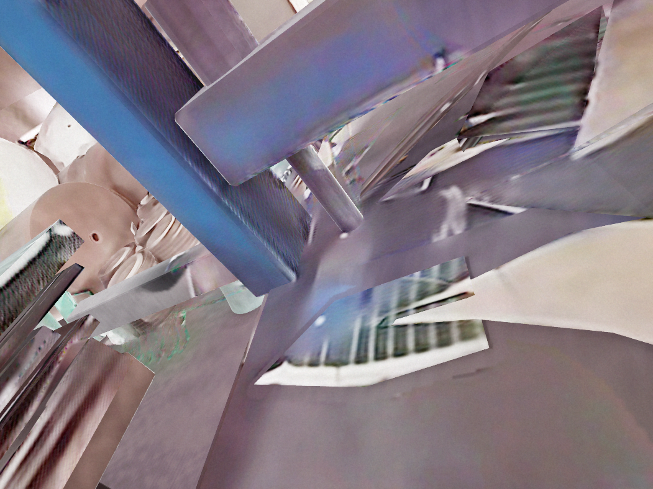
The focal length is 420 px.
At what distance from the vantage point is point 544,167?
0.227 metres

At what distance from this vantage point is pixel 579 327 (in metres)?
0.153

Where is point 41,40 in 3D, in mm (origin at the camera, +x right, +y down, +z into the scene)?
(-144, -103, 203)

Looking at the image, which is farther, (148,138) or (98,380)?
(98,380)

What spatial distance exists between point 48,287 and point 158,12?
18.2 cm

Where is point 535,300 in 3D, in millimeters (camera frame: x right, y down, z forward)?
(83, 22, 172)

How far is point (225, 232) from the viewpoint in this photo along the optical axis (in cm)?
26.9

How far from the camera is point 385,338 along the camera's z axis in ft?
0.661

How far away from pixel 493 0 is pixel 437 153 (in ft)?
0.429

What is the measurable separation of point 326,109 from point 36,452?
0.244 metres

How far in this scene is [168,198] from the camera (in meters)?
0.258

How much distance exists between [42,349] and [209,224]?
0.120 metres

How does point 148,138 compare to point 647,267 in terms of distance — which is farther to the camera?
point 148,138

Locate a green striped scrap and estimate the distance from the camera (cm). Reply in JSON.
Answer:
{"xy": [375, 353], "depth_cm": 19.8}

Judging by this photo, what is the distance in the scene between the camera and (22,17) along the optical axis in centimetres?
19.6

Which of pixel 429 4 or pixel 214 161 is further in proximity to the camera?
pixel 214 161

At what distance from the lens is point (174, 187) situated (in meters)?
0.252

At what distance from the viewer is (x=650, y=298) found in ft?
0.481
